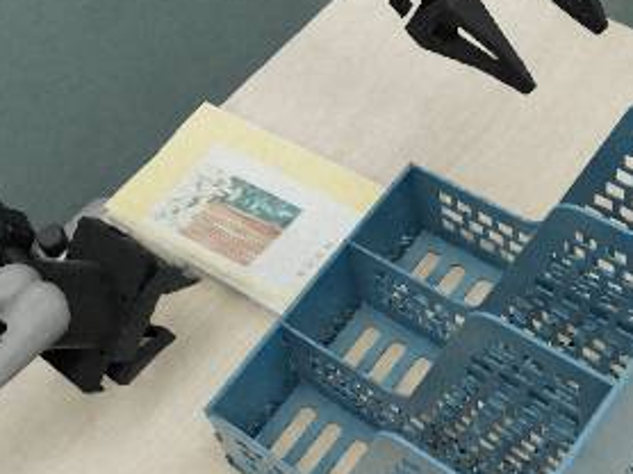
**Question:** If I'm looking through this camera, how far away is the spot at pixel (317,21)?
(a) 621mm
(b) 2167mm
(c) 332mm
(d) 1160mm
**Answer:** d

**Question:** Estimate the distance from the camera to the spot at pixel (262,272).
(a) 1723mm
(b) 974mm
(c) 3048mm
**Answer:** b

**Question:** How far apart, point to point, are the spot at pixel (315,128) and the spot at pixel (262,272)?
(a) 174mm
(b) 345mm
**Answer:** a

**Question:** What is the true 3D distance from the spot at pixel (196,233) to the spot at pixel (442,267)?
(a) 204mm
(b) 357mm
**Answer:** a

